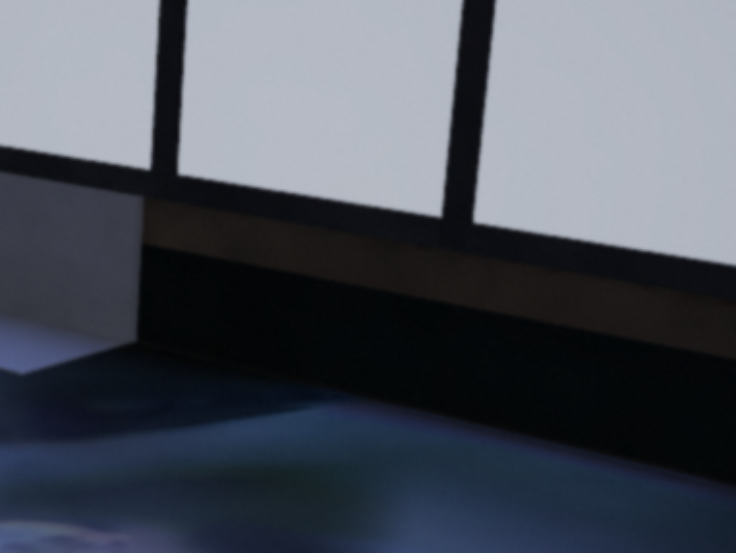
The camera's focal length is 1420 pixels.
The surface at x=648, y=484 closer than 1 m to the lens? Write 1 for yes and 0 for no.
0
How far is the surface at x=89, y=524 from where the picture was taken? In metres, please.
About 1.82 m.
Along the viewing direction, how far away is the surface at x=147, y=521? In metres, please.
I'd say 1.85 m.
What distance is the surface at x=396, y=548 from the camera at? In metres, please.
It's roughly 1.84 m from the lens.
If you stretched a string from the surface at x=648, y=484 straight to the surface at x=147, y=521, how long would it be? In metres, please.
approx 0.79 m
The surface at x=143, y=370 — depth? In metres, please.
Roughly 2.54 m from the viewpoint.
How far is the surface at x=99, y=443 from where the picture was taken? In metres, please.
It's about 2.13 m away.
